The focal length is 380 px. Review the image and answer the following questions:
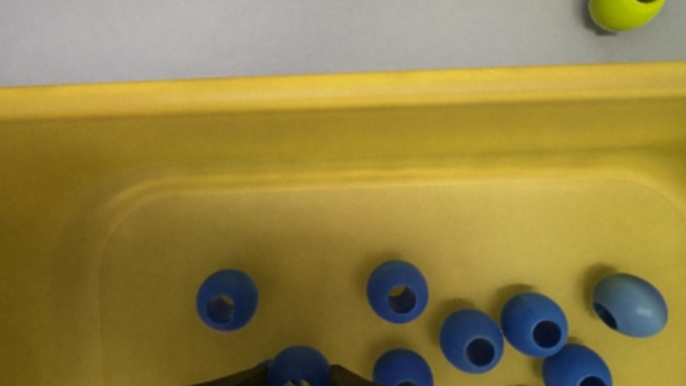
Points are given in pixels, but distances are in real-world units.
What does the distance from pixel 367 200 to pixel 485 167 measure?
0.040 m

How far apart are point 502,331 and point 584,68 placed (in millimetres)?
90

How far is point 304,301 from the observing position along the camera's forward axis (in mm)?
126

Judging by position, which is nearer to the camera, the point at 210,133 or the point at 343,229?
the point at 210,133

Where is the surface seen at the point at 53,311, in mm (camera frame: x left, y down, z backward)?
(91, 37, -116)

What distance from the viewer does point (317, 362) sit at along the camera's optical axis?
100 mm

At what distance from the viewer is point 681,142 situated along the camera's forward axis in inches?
4.27

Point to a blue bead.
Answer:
[470, 338]

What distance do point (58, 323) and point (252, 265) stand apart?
63mm

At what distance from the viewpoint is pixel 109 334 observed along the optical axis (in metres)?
0.125

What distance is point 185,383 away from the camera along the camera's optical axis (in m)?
0.127

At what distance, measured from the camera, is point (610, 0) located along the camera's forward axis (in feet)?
0.370

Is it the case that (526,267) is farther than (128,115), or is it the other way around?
(526,267)

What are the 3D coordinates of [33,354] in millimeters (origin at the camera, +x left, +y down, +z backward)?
(91, 47, -110)

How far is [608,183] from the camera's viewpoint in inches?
5.00

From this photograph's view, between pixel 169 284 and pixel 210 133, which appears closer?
pixel 210 133

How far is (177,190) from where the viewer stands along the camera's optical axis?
0.401 feet
